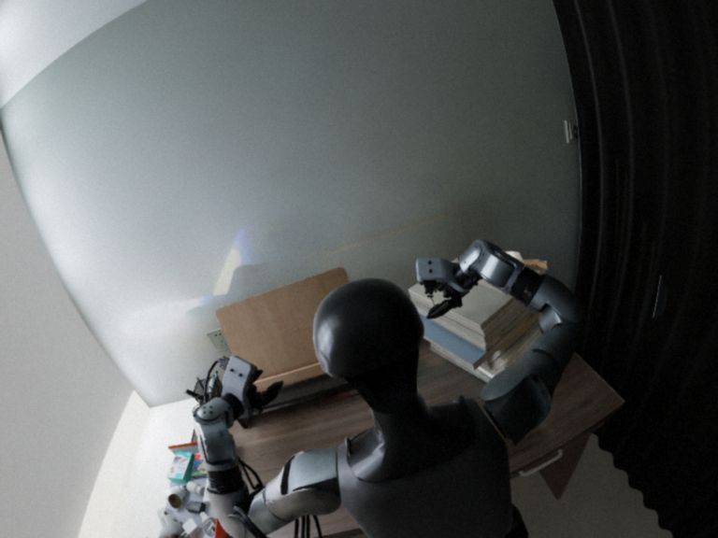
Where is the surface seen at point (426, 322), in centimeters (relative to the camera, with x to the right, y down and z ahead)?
(17.0, 13.5, 81.8)

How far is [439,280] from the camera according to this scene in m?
0.601

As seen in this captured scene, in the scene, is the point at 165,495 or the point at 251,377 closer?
the point at 251,377

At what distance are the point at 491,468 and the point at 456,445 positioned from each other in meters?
0.059

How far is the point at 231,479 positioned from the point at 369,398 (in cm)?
28.0

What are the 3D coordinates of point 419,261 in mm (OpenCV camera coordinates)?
(114, -15, 623)

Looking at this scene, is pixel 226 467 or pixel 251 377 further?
pixel 251 377

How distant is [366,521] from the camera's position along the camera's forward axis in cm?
31.3

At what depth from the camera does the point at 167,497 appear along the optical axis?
0.616 m

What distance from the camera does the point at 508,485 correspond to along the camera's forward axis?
327 mm

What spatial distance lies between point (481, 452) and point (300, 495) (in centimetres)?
21.8

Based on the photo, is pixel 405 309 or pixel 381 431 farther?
pixel 381 431

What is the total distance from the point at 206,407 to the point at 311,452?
209 mm

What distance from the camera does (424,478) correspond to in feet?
0.997

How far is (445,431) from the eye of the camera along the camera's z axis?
320 mm

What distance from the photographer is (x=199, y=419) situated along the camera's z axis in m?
0.457

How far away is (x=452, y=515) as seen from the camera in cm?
31.2

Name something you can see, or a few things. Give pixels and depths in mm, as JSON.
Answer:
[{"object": "teal bandage box", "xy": [178, 469], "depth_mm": 724}, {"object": "stacked book", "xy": [524, 314], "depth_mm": 716}]
